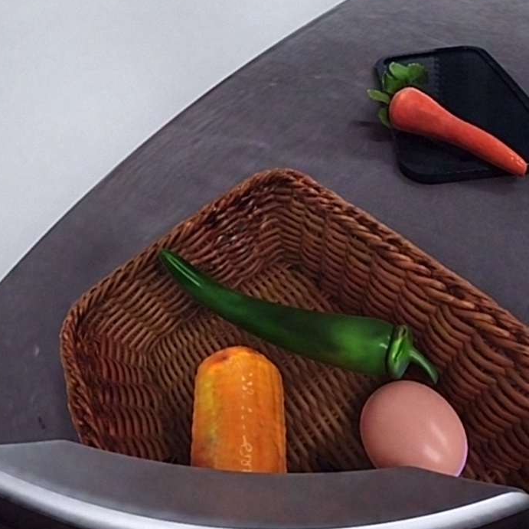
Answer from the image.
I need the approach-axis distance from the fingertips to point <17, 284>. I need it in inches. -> 10.0 in.
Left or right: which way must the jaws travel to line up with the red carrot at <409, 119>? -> Right.
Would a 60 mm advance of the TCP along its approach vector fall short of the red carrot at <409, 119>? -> Yes.
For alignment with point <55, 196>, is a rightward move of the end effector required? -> No.
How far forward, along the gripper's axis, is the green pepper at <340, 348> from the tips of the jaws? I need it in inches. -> 0.7 in.
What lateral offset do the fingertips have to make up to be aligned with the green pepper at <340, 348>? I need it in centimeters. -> Right by 4.5 cm.
